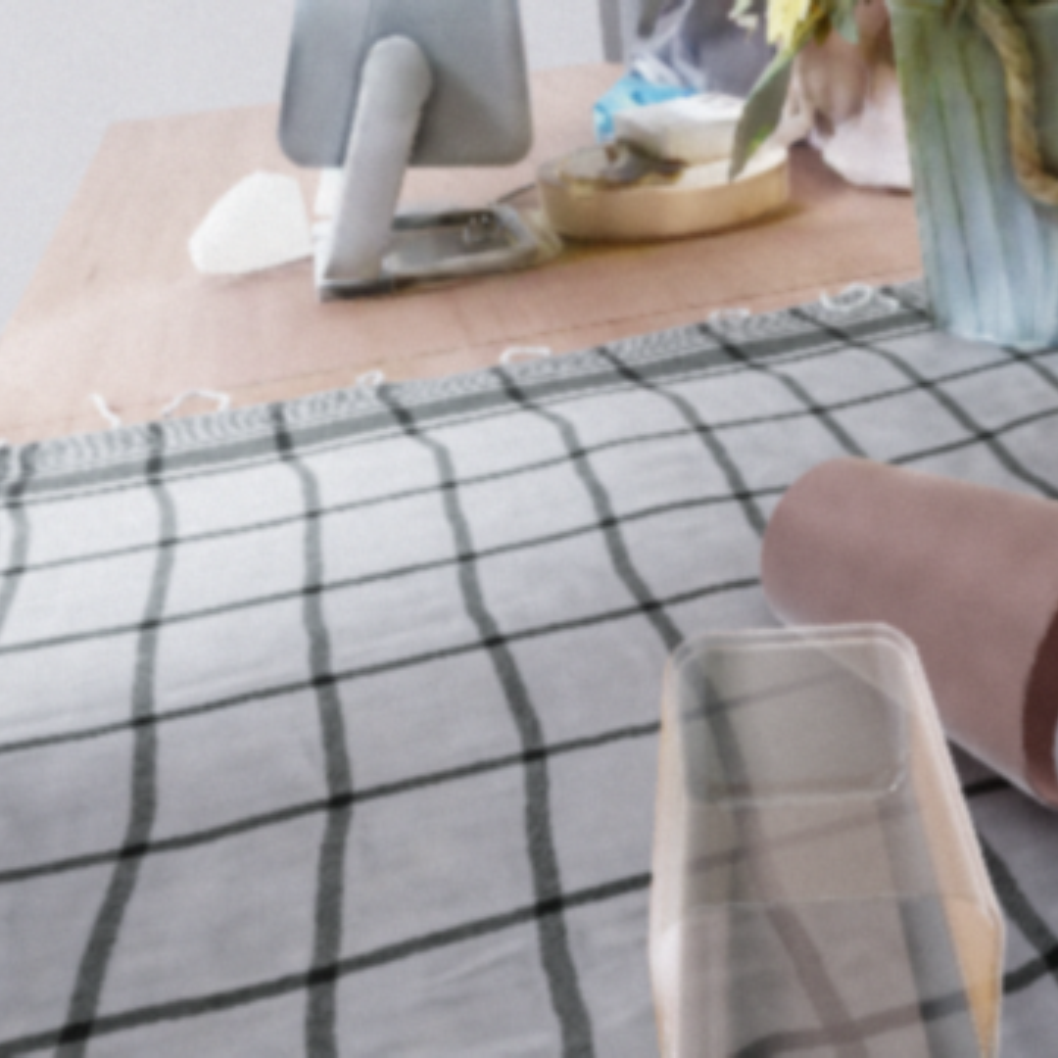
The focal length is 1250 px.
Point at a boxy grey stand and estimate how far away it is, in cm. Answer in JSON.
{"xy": [374, 80], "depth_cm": 71.0}
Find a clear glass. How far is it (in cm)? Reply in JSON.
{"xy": [900, 956], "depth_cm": 28.0}
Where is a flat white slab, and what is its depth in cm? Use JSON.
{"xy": [260, 218], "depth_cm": 81.3}
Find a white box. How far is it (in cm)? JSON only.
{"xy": [674, 142], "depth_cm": 84.5}
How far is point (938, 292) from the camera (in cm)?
62.1
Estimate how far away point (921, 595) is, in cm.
31.6
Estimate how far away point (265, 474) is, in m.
0.538
